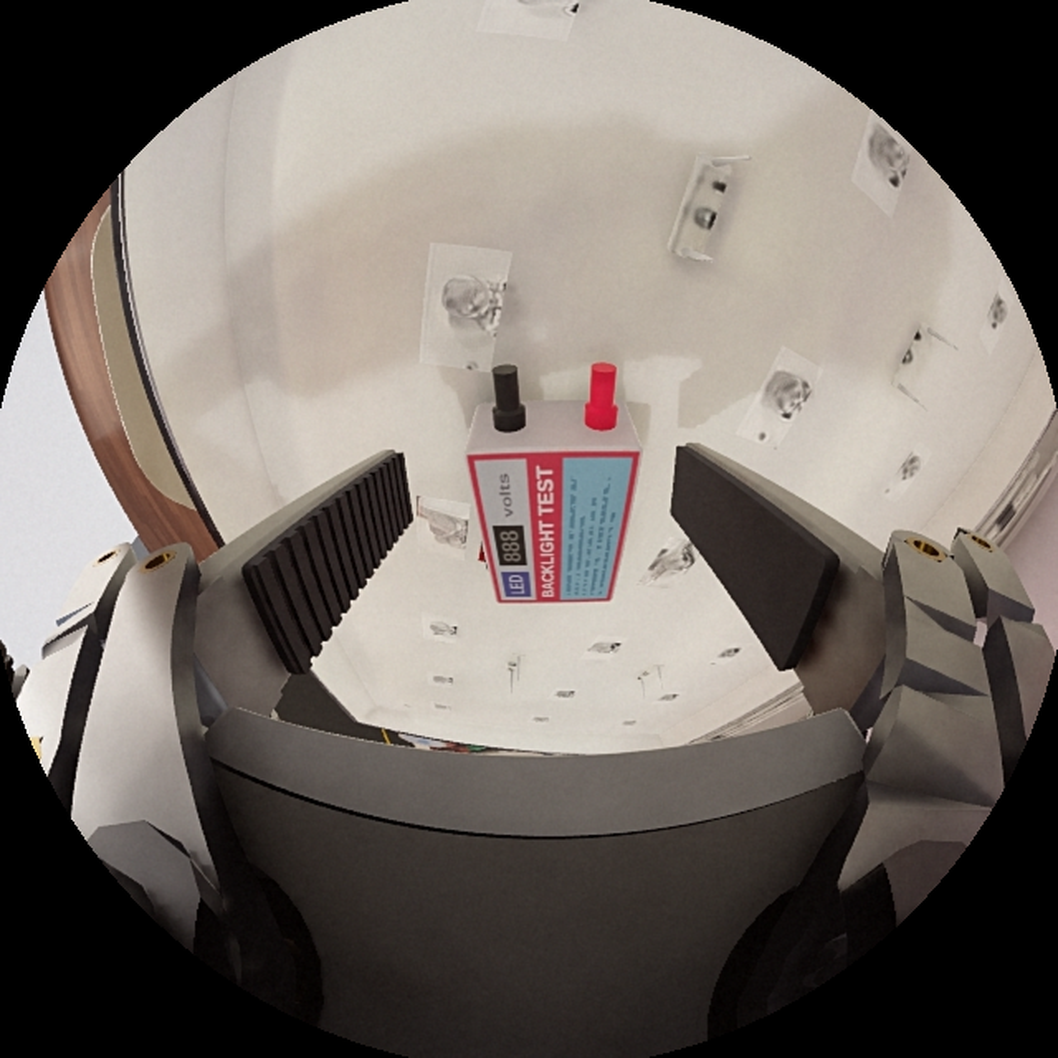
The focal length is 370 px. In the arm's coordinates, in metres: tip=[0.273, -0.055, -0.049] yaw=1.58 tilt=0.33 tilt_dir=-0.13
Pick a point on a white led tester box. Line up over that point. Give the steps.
White led tester box: pixel (552, 551)
Where the gripper would land: (541, 459)
Gap right in the picture ≈ 0.003 m
Gap up in the picture ≈ -0.044 m
Picture right, in the arm's axes = (cos(yaw), sin(yaw)) = (cos(1.58), sin(1.58)) = (-0.009, 1.000)
Picture up, in the arm's axes = (-sin(yaw), cos(yaw)) = (-1.000, -0.009)
Move = gap right × picture right + gap up × picture up = 0.003 × (-0.009, 1.000) + (-0.044) × (-1.000, -0.009) = (0.044, 0.003) m
Goal = tip + move = (0.273, -0.055) + (0.044, 0.003) = (0.317, -0.052) m
Length of the move = √(0.044² + 0.003²) = 0.044 m
Already lined up (within 0.02 m)? 0.044 ≥ 0.02, so no
